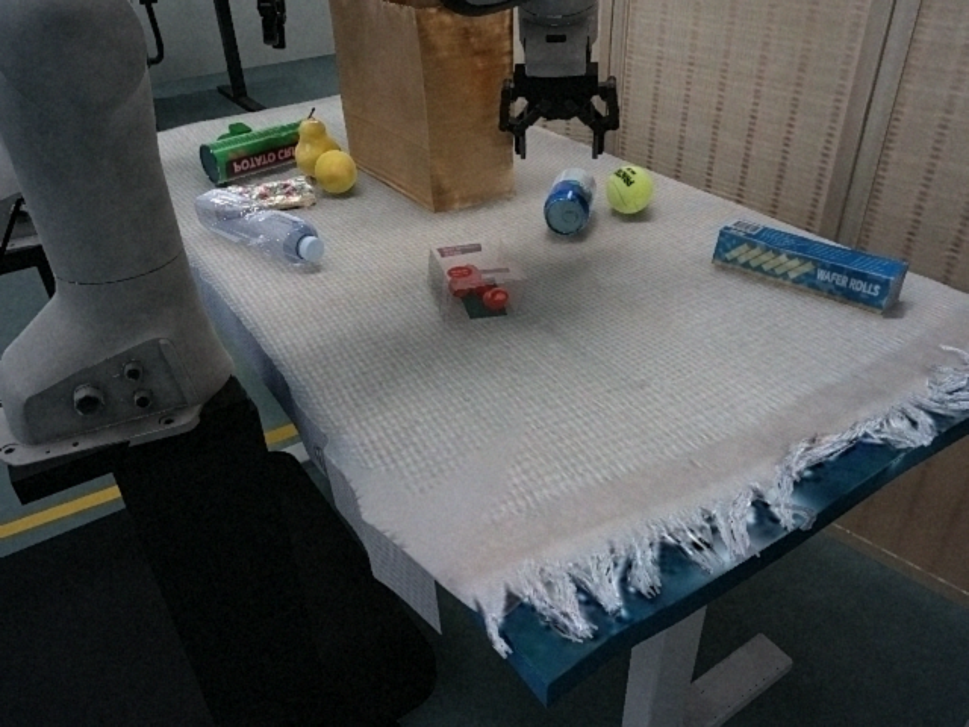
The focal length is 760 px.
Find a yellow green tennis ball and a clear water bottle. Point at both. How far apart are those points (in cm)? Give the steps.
Yellow green tennis ball: at (626, 190), depth: about 107.1 cm
Clear water bottle: at (244, 215), depth: about 101.5 cm
Gap in the image plane: about 52.1 cm
Depth gap = 107.1 - 101.5 = 5.6 cm
Total distance = sqrt(gap in the image plane^2 + depth gap^2) = sqrt(52.1^2 + 5.6^2) = 52.4 cm
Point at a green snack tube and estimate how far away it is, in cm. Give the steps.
Position in the image: (227, 156)
Edges: (252, 132), (262, 170)
Size in the image = sqrt((262 - 252)^2 + (170 - 132)^2) = 39 px
Actual size: about 6.4 cm
Distance from the camera = focal length * actual size / size in the image = 760 * 6.4 / 39 = 124.7 cm
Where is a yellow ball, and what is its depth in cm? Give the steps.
Position in the image: (336, 177)
Edges: (314, 171), (356, 171)
Size in the image = 356 - 314 = 42 px
Actual size: about 6.4 cm
Distance from the camera = focal length * actual size / size in the image = 760 * 6.4 / 42 = 115.8 cm
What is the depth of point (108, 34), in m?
0.492
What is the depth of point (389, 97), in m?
1.127
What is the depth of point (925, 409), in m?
0.723
